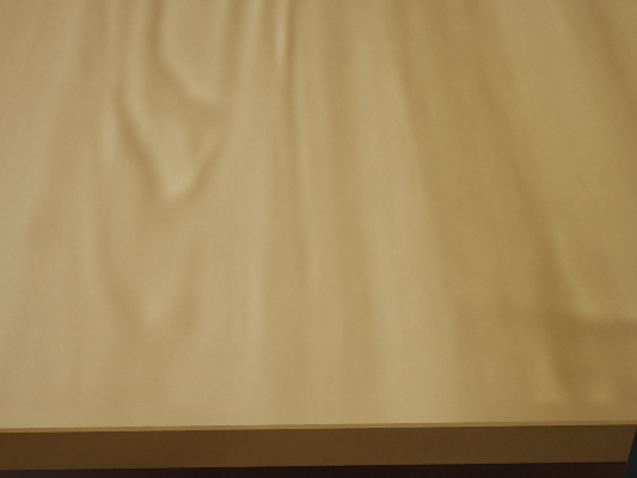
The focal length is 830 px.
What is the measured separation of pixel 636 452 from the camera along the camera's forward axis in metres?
0.113

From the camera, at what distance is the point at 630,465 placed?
0.115 m

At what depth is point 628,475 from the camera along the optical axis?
0.116 meters

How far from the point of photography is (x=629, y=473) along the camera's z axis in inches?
4.56
